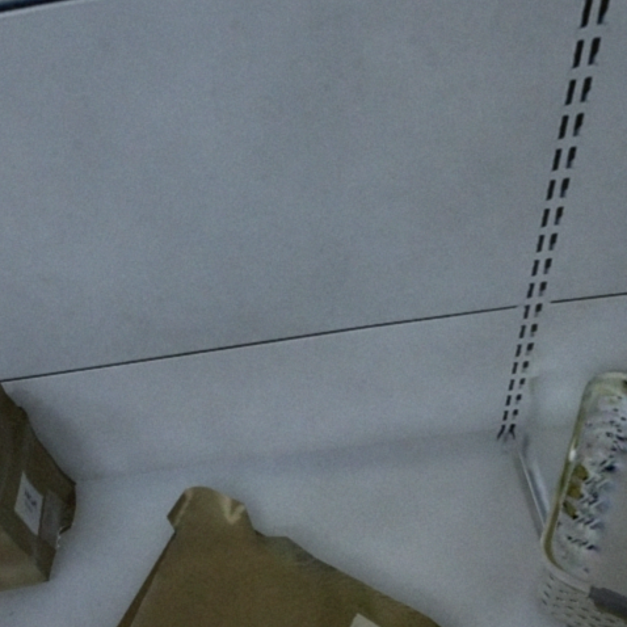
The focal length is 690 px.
[request] Estimate the camera's range to the white plastic basket located at column 622, row 569.
[reply] 24.5 inches
[request] Estimate the camera's range to the surface at column 307, row 577.
[reply] 24.0 inches
[request] Give me the depth of the surface at column 16, row 436.
[reply] 24.3 inches
[request] Measure the straight-line distance from the white plastic basket located at column 622, row 569 to the surface at column 555, row 518.
[reply] 4.7 inches
[request] What is the Euclidean distance between the surface at column 590, row 613 and the surface at column 16, row 436?
[reply] 20.5 inches
